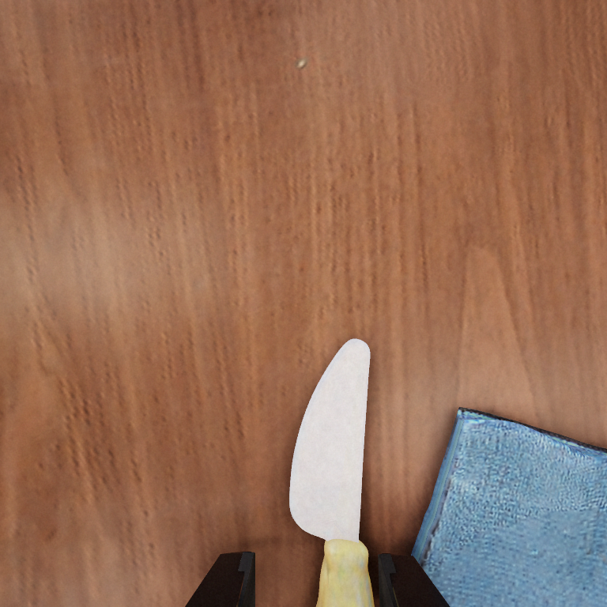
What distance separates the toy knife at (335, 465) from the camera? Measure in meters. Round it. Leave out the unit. 0.12
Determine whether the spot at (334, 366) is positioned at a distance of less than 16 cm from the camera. Yes
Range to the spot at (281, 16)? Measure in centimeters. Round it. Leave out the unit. 13
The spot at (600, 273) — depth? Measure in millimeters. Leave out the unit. 124
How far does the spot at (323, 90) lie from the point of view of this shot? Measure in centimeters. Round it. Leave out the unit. 13
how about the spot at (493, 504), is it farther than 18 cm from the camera No
